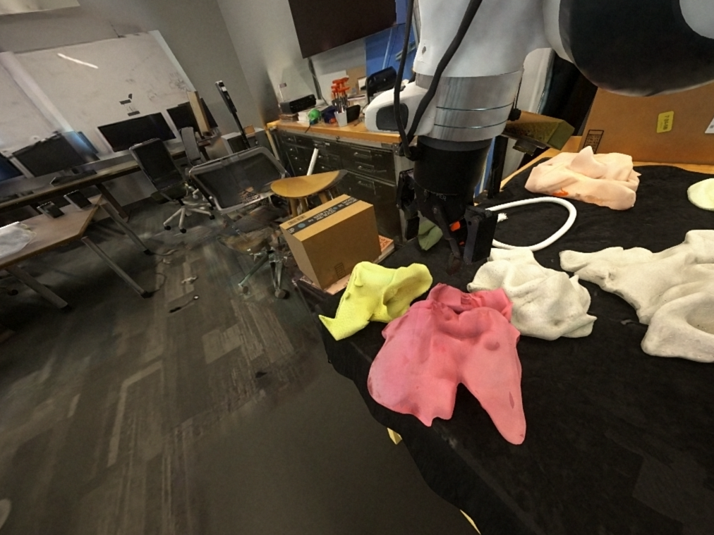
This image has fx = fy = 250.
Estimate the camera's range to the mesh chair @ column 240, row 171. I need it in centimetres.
The mesh chair @ column 240, row 171 sits about 145.8 centimetres away.

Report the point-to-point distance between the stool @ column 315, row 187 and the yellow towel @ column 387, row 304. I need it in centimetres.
Close to 112.8 centimetres.

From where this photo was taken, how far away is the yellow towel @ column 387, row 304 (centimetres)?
48.1 centimetres, roughly.

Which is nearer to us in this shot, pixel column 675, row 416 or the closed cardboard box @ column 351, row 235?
Should be pixel column 675, row 416.

